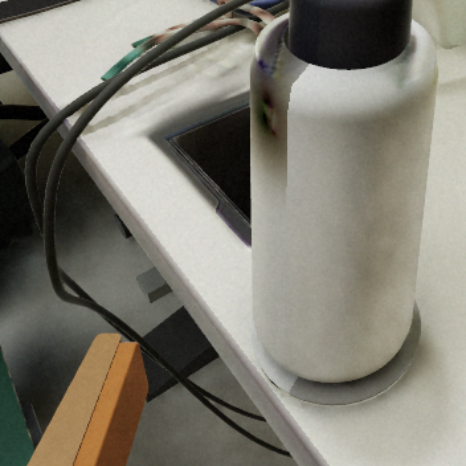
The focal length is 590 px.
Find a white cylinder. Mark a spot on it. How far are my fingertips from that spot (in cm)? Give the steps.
Where the fingertips would meet: pixel (350, 364), depth ~ 10.4 cm
White cylinder: pixel (311, 281), depth ~ 14.8 cm
Forward = object depth - fingertip depth = 14.8 - 10.4 = 4.4 cm
Right of the fingertips ~ -0.8 cm
Down from the fingertips ~ -0.6 cm
Straight-line distance = sqrt(forward**2 + right**2 + down**2) = sqrt(4.4**2 + (-0.8)**2 + (-0.6)**2) = 4.5 cm
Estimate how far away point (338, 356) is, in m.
0.17
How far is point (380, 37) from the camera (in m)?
0.12
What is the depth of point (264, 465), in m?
0.89
